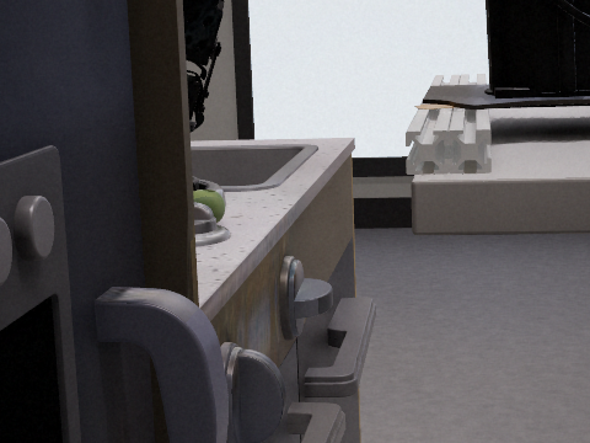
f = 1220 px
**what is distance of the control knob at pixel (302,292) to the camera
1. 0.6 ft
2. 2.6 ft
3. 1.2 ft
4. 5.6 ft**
2. 2.6 ft

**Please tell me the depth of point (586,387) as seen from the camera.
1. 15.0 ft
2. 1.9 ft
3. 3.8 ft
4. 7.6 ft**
4. 7.6 ft

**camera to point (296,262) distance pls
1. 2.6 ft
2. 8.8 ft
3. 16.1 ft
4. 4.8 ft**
1. 2.6 ft

